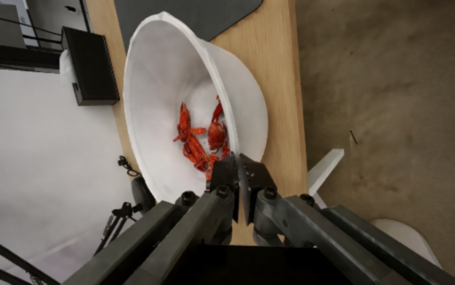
[request] Tell me the sideways offset of the red shell scraps relative to the end effector. (in m) Tell me briefly.
[reply] Something like 0.014 meters left.
[request] I need the approach-axis distance from the fingertips to the red shell scraps. (in m) Tell me briefly.
[reply] Approximately 0.090 meters.
